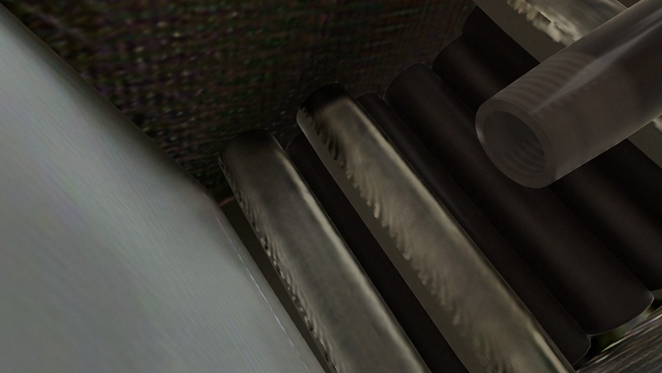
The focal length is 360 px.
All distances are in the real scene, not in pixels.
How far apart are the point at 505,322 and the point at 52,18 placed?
4.34 inches

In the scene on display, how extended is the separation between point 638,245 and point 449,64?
7.9 cm

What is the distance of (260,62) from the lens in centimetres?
10.2

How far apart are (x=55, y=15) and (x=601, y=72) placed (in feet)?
0.320

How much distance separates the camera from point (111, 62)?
0.259 feet

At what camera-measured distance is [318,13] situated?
10.0 cm

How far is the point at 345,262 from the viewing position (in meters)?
0.092

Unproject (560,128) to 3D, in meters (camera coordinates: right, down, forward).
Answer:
(0.038, -0.010, 0.060)

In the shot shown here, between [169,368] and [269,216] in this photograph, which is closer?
[169,368]

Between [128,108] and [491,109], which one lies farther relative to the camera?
[128,108]

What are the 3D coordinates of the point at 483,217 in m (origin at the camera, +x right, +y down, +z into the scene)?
(0.046, 0.009, 0.109)

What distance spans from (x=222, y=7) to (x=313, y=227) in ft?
0.187

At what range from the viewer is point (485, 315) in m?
0.082

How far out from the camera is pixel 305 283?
9.0 cm

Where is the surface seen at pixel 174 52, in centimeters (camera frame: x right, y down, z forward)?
(-3.7, -3.2, 8.6)

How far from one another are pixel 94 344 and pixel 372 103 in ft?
0.358

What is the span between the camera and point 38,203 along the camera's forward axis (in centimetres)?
3.4

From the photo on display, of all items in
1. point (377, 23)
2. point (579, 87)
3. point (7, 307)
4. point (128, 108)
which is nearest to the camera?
point (7, 307)

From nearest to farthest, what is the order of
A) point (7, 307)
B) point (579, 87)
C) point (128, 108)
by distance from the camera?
point (7, 307) → point (579, 87) → point (128, 108)

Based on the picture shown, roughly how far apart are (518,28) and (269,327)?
104mm

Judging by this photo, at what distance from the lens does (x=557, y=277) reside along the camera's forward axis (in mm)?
102

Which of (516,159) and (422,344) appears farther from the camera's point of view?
(422,344)

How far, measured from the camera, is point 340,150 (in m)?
0.103
